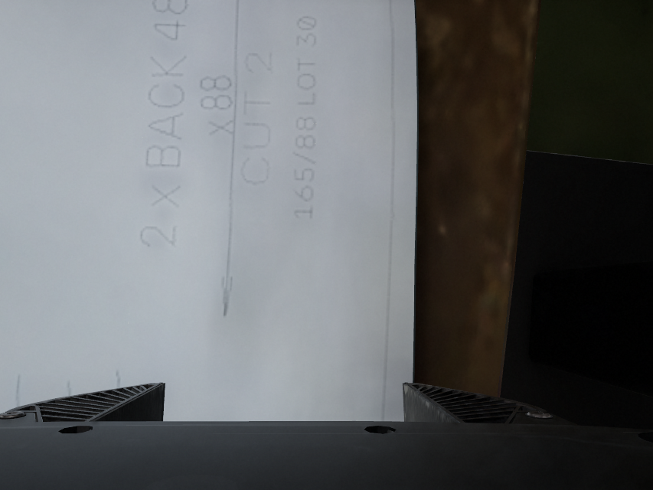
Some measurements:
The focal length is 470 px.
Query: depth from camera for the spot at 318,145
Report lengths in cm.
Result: 21.8 centimeters.
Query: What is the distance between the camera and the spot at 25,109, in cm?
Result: 21.4 centimeters.
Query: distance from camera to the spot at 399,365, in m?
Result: 0.206 meters.
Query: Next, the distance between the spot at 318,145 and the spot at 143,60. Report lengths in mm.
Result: 94 millimeters.
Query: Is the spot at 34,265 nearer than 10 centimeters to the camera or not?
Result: No.
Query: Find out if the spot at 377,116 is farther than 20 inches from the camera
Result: No.
